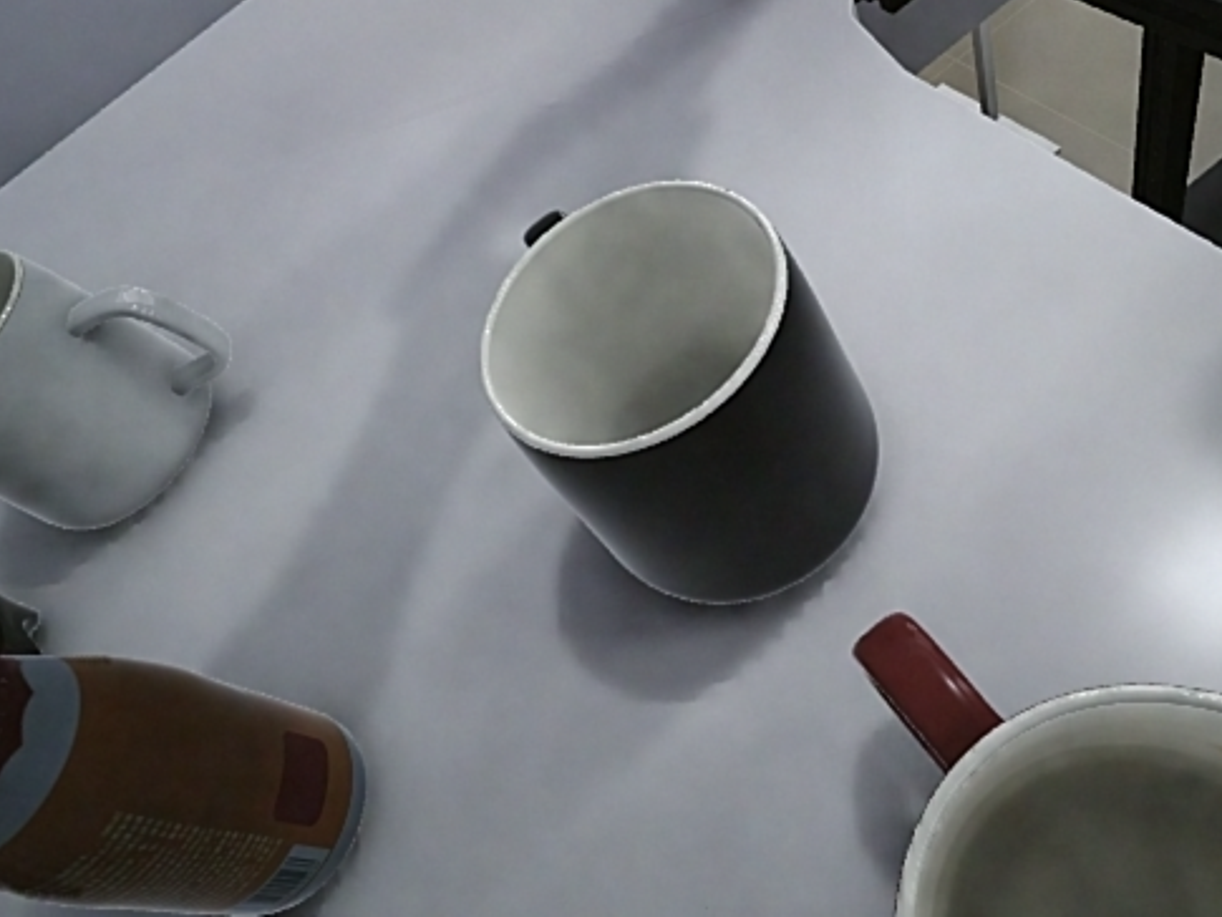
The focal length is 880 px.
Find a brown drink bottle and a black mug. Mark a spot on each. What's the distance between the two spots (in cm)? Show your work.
Brown drink bottle: pixel (84, 814), depth ~ 19.8 cm
Black mug: pixel (714, 366), depth ~ 30.3 cm
Gap in the image plane ~ 17.9 cm
Depth gap = 30.3 - 19.8 = 10.5 cm
Straight-line distance = sqrt(gap in the image plane**2 + depth gap**2) = sqrt(17.9**2 + 10.5**2) = 20.8 cm
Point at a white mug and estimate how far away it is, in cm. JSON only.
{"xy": [64, 374], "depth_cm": 34.1}
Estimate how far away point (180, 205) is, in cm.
51.2
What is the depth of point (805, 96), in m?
0.367
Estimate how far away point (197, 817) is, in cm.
21.8
